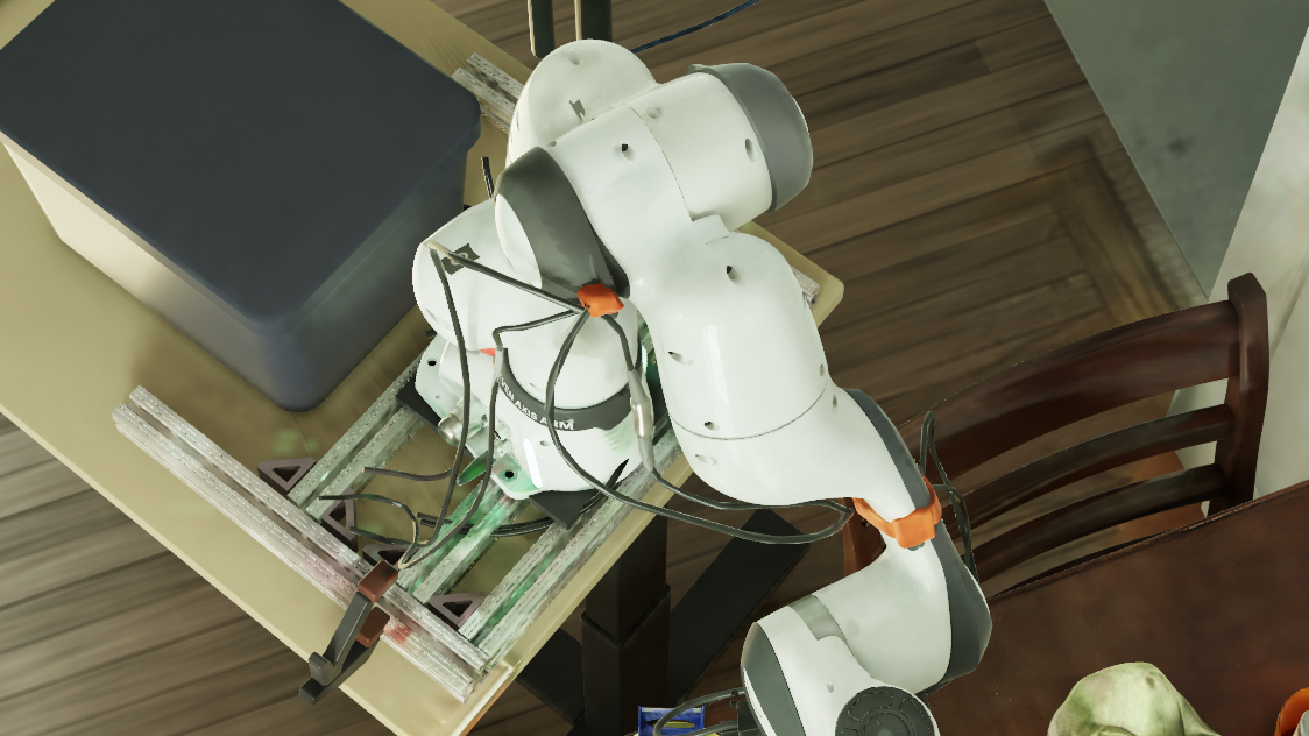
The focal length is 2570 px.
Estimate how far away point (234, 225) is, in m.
2.204
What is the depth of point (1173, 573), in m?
2.281
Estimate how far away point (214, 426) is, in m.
2.376
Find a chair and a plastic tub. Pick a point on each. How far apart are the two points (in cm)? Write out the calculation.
Chair: at (1191, 354), depth ~ 222.8 cm
Plastic tub: at (132, 83), depth ~ 228.1 cm
Difference across the image ~ 95.6 cm
Depth difference = 228.1 - 222.8 = 5.3 cm
Straight-line distance = sqrt(difference across the image**2 + depth difference**2) = sqrt(95.6**2 + 5.3**2) = 95.7 cm
